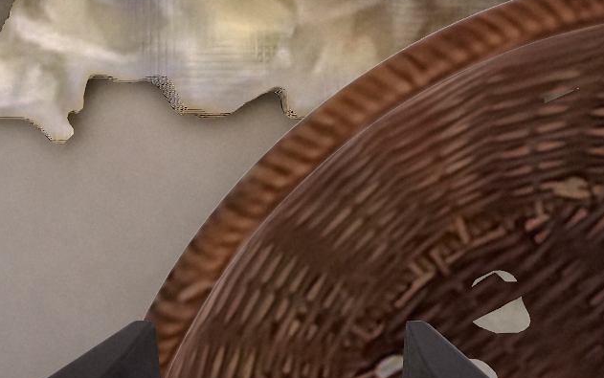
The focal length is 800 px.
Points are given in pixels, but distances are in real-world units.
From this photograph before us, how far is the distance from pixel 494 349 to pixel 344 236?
0.166 feet

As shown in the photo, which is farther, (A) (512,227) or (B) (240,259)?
(A) (512,227)

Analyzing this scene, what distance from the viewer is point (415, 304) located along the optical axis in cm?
20.7

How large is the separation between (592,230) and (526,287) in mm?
23

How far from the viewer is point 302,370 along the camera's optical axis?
0.672 ft

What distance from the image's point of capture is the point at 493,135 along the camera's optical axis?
19.2cm

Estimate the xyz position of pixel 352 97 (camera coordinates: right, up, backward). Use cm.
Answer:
(0.9, 1.6, -13.9)

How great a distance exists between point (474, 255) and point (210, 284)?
0.087 m

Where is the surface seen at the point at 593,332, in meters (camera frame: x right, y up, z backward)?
(0.076, -0.037, -0.208)

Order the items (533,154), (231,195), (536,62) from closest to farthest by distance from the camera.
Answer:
(231,195) → (536,62) → (533,154)

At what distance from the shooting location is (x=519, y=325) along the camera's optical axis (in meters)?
0.206

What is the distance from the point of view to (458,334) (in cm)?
20.7

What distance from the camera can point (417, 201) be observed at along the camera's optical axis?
0.198 metres

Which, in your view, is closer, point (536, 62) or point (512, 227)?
point (536, 62)

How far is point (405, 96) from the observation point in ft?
0.459

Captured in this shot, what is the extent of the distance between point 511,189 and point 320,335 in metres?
0.061

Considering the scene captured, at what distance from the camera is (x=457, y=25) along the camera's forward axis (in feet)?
0.457

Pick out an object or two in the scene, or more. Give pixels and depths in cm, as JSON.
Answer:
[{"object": "pale flat scrap", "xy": [514, 322], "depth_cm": 20.6}]
